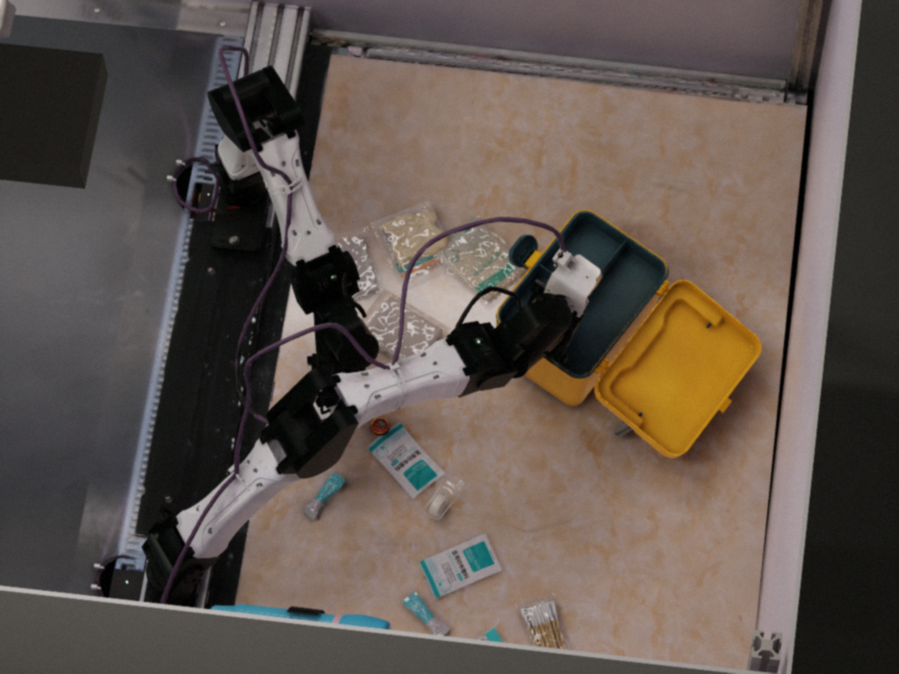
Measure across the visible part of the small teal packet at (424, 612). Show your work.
True size ≈ 7.4 cm
Edge pixels: (408, 596), (445, 634)
Apparent size = √((445 − 408)² + (634 − 596)²) = 53 px
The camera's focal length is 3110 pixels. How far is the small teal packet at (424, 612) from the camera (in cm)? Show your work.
Distance from the camera = focal length × true size / apparent size = 3110 × 7.4 / 53 = 434.2 cm
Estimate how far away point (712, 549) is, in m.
4.24
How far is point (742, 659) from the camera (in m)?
4.18
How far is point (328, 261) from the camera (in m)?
4.13
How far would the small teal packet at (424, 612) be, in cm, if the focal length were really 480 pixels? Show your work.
Distance from the camera = focal length × true size / apparent size = 480 × 7.4 / 53 = 67.0 cm
